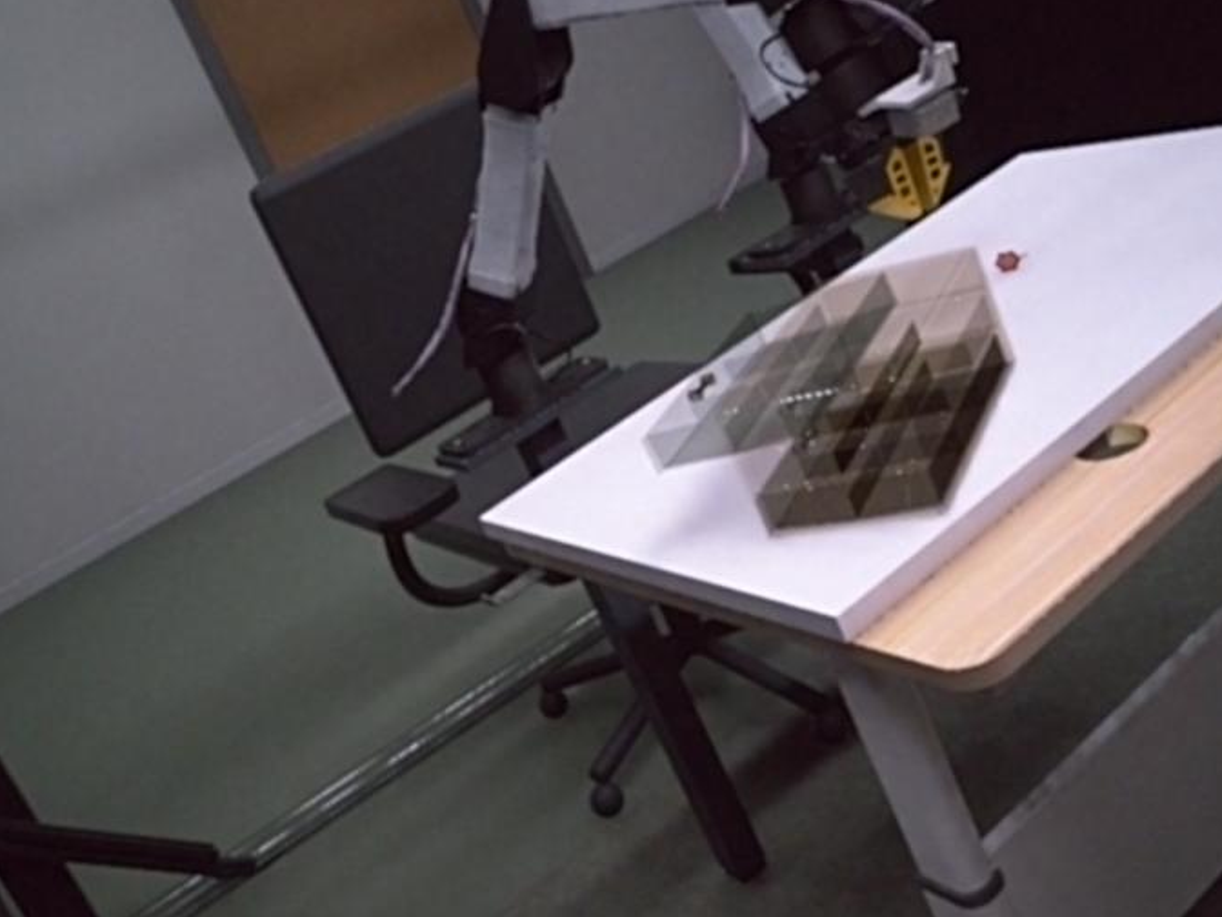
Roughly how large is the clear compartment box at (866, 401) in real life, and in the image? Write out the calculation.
Actual size ≈ 29.0 cm
Edges: (647, 453), (1014, 366)
Apparent size = sqrt((1014 - 647)^2 + (453 - 366)^2) = 377 px
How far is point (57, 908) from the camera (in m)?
1.96
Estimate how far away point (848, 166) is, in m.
1.19
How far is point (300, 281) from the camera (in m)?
1.96
